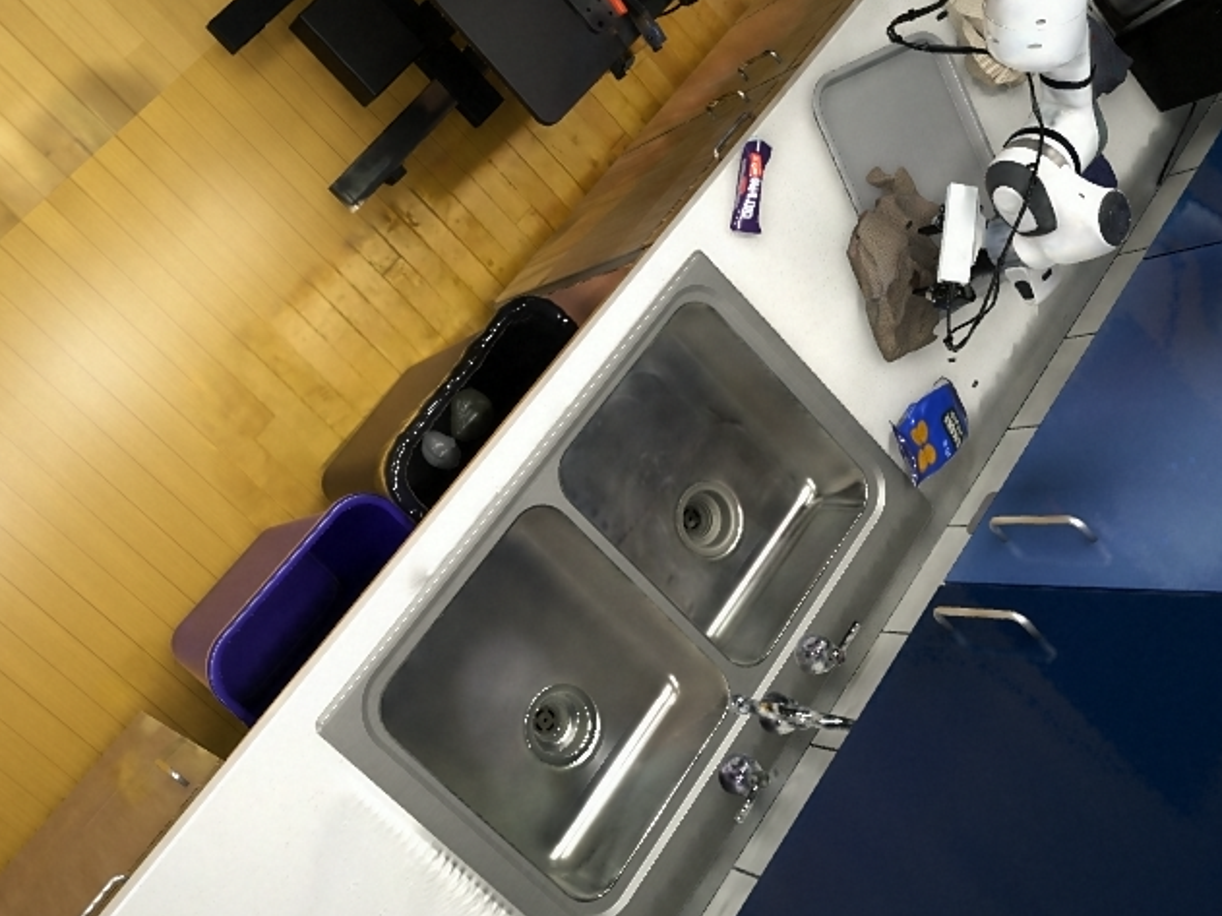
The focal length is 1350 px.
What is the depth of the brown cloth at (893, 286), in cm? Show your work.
Physical size ≈ 28.0 cm
Endpoints: (891, 176), (895, 359)
Size in the image = sqrt((895 - 891)^2 + (359 - 176)^2) = 183 px
Depth = focal length * physical size / size in the image = 1350 * 28.0 / 183 = 206.6 cm
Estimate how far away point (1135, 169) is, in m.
2.317
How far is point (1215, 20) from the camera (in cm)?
216.5
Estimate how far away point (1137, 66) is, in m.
2.319
